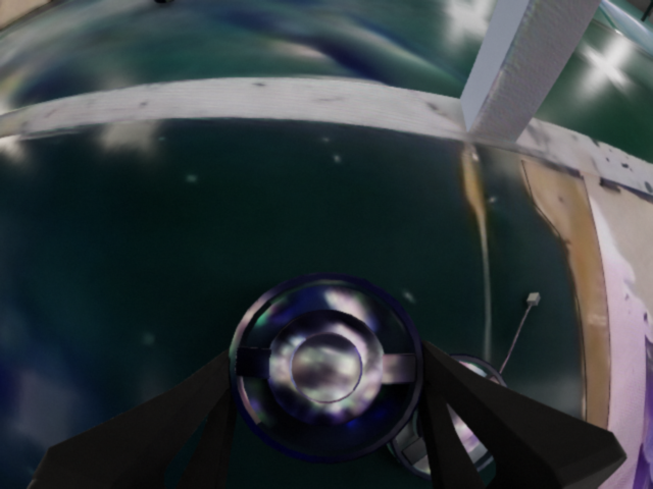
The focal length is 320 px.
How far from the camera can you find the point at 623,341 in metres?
0.150

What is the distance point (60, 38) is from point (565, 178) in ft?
2.369

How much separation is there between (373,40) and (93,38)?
397 mm

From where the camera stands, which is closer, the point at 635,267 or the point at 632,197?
the point at 635,267

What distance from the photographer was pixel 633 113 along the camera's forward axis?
256 millimetres

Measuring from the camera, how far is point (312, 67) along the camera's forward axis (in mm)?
246

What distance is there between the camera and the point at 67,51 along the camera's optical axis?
30.2cm

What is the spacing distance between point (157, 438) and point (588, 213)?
28.3 centimetres

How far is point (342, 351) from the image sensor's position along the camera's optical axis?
9.5 cm

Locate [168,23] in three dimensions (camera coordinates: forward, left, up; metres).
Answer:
(0.297, 0.195, 0.273)

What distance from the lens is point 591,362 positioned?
14.8 centimetres

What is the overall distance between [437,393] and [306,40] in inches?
12.02

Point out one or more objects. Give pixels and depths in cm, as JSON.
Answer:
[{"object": "dark disc", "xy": [322, 330], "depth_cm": 10.0}]

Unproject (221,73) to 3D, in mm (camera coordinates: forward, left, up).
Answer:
(246, 92, 151)

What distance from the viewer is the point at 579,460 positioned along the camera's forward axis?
0.106 ft

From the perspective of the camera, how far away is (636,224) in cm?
18.7

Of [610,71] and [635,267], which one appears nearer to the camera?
[635,267]

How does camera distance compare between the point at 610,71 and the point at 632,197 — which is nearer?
the point at 632,197
